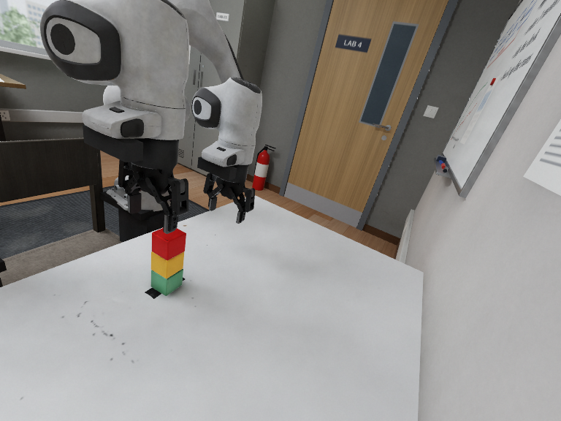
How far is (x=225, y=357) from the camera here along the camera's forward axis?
0.47m

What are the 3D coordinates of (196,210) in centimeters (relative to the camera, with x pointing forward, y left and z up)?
(225.2, 74.2, 0.3)

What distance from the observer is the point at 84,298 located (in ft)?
1.66

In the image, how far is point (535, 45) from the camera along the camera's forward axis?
2.410 feet

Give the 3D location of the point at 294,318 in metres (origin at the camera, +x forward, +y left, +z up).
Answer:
(0.581, -0.031, -0.244)

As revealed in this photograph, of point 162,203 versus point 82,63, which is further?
point 162,203

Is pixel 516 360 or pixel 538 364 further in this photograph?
pixel 516 360

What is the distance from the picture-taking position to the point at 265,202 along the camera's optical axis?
44.23 inches

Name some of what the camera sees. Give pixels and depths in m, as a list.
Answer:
- green block (173, 284): 0.561 m
- yellow block (160, 268): 0.532 m
- red block (162, 241): 0.502 m

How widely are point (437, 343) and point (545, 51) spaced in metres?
0.75

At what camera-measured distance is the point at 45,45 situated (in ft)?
1.06

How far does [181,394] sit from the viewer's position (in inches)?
15.61

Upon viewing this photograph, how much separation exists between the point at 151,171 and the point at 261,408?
41.7cm

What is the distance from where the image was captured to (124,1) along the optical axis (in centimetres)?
30.8

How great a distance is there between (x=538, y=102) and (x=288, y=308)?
2.357 feet

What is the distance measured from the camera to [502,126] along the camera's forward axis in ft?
2.33

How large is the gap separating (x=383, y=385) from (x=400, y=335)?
0.520 ft

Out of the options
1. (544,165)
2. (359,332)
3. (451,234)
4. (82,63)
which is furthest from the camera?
(451,234)
